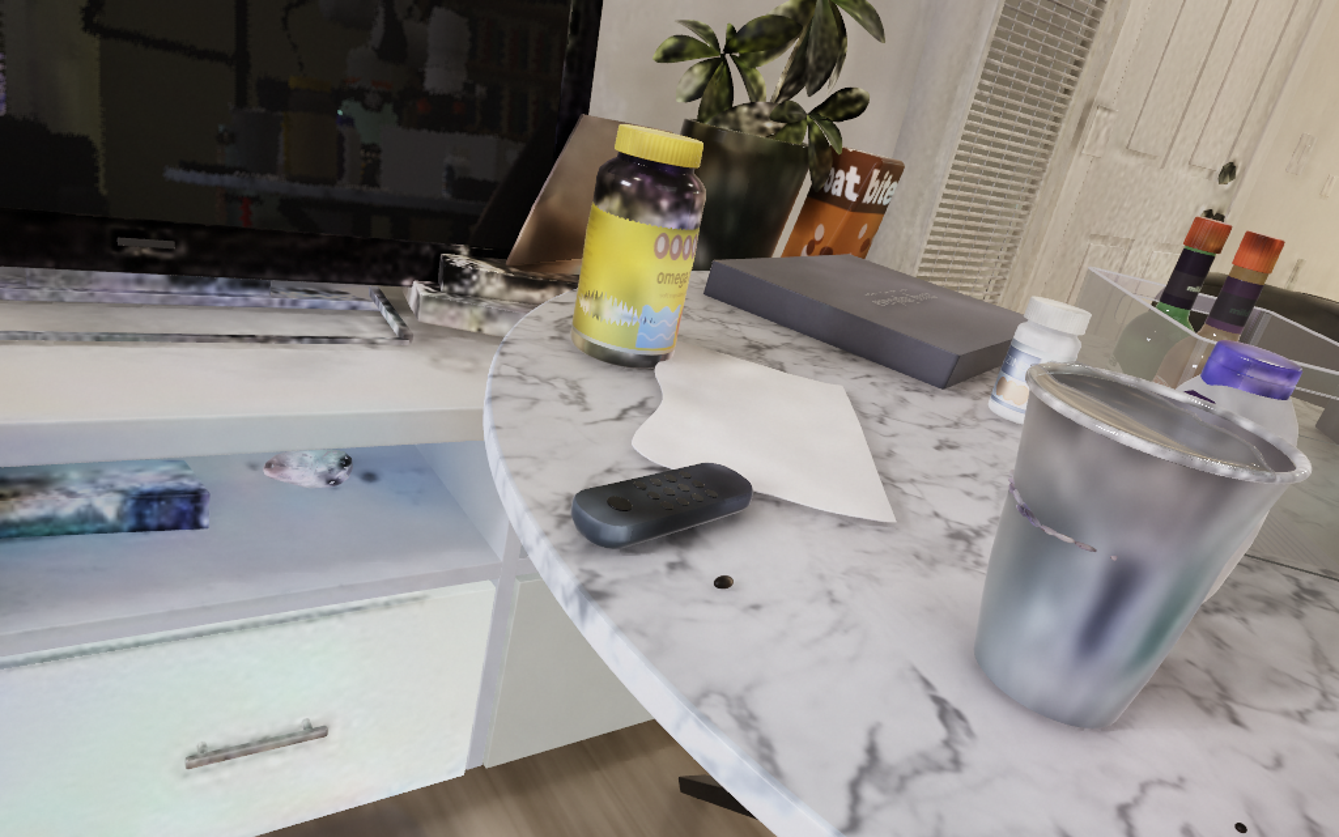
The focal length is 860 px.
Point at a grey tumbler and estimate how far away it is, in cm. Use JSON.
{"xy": [1150, 504], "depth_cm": 29.3}
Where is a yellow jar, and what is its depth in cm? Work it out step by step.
Pixel: (655, 241)
Endpoints: (616, 364), (656, 161)
Size in pixels = sqrt((656 - 616)^2 + (364 - 161)^2) = 207 px
Actual size ≈ 14.1 cm
Depth = focal length * actual size / size in pixels = 860 * 14.1 / 207 = 58.6 cm
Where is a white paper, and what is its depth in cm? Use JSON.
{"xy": [790, 457], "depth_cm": 52.6}
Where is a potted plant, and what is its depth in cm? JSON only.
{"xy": [744, 165], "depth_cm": 110.0}
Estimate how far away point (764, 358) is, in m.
0.712
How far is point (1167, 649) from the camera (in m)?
0.325
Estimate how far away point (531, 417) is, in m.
0.503
